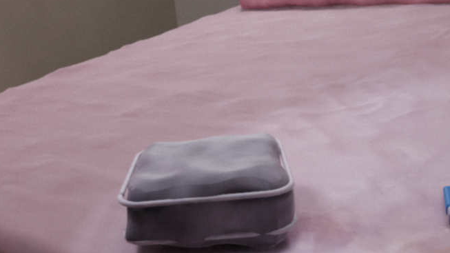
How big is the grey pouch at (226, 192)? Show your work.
Physical size ≈ 17.1 cm
Endpoints: (118, 201), (293, 187)
Apparent size = √((293 - 118)² + (201 - 187)²) = 176 px
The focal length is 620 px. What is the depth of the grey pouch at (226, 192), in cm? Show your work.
Distance = focal length · physical size / apparent size = 620 · 17.1 / 176 = 60.2 cm
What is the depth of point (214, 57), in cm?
152.4
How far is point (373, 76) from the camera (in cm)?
116.4
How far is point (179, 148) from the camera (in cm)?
71.4
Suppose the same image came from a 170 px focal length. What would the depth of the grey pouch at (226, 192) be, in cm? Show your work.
Distance = focal length · physical size / apparent size = 170 · 17.1 / 176 = 16.5 cm
